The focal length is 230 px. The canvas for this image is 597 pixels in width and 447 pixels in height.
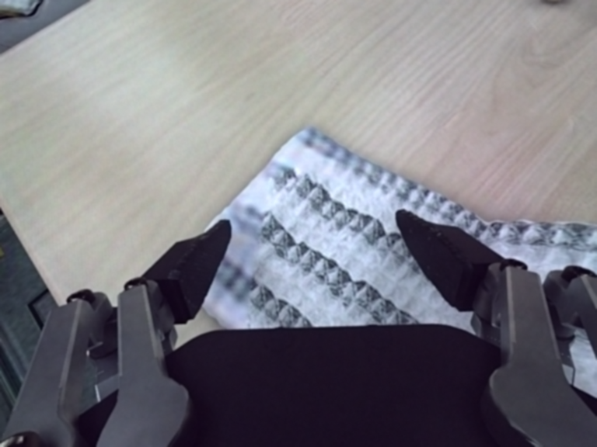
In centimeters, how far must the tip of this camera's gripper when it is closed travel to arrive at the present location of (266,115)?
9.3

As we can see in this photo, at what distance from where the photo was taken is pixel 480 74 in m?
0.175

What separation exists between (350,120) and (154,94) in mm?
161

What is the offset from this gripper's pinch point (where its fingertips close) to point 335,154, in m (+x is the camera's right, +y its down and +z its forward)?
(0.018, -0.043, 0.016)

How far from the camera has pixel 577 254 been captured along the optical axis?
96 mm

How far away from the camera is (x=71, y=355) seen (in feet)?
0.133

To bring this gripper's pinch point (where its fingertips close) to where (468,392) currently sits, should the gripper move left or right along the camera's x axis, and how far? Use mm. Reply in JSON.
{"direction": "right", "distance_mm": 20}

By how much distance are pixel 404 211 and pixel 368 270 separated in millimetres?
39

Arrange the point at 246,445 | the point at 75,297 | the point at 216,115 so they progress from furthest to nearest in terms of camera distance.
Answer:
the point at 216,115 > the point at 75,297 > the point at 246,445

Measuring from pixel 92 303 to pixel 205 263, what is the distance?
0.117 feet

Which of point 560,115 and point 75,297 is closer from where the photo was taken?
point 75,297

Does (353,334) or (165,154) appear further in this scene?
(165,154)

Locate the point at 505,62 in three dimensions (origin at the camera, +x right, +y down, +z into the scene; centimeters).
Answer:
(16.2, -12.6, 17.7)

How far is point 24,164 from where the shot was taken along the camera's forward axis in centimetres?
17.2

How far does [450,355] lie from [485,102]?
202mm

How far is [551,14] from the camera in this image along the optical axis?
189mm

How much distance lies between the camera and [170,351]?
6.7cm

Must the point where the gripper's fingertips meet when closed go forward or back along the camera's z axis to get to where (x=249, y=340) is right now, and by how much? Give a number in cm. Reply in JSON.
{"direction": "back", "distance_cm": 9.0}

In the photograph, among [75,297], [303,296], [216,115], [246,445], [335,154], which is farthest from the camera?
[216,115]

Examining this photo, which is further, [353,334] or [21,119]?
[21,119]

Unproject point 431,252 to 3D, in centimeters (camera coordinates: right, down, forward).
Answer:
(5.2, 1.1, 8.8)

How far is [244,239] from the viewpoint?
140 millimetres

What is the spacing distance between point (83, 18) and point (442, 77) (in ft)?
1.083

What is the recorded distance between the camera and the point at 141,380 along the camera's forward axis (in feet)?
0.116

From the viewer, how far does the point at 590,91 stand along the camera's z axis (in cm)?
16.6

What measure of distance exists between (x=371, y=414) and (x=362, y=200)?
0.390 feet

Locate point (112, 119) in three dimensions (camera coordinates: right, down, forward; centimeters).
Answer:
(-14.8, -8.2, 18.0)
